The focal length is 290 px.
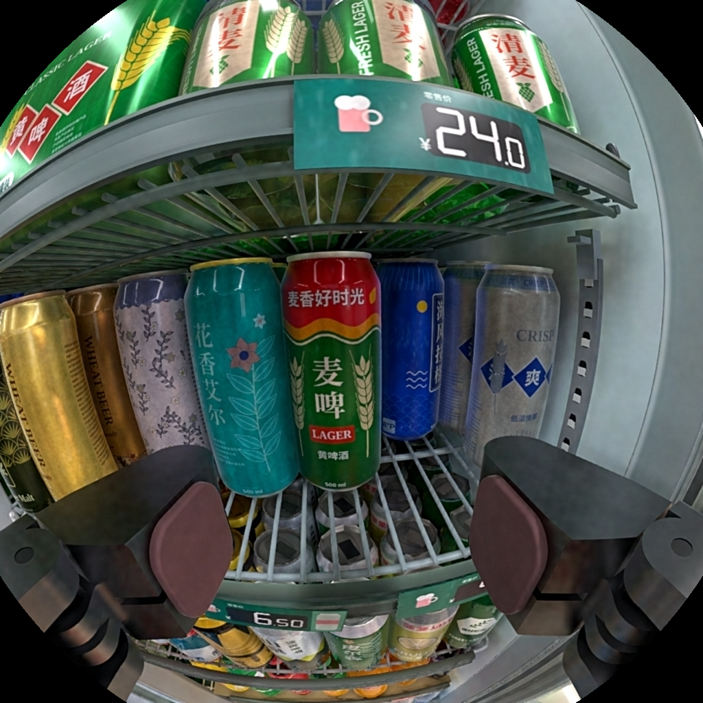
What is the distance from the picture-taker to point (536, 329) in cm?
16.1

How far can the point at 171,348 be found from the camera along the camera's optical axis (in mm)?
160

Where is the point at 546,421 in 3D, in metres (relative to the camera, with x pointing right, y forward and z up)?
(0.167, 0.202, -0.060)

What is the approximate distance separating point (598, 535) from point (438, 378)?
0.742 feet

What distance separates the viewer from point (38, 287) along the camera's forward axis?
0.548 ft

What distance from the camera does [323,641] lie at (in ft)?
0.63

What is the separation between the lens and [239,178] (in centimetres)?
8.1

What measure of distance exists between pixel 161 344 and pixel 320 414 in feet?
0.36

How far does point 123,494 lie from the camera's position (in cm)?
4.4

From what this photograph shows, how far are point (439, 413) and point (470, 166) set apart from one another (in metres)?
0.25

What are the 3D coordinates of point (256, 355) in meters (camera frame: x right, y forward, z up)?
(-0.055, 0.160, -0.002)

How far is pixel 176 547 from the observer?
4.1 centimetres

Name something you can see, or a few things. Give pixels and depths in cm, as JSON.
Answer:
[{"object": "teal can", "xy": [252, 331], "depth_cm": 15.6}, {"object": "tall silver can", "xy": [504, 403], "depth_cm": 18.0}]

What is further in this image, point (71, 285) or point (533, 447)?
point (71, 285)

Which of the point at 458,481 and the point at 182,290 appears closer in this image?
the point at 182,290

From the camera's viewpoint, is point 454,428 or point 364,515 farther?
point 364,515

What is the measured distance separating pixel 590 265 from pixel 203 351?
247 millimetres

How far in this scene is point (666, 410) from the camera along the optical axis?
86 millimetres
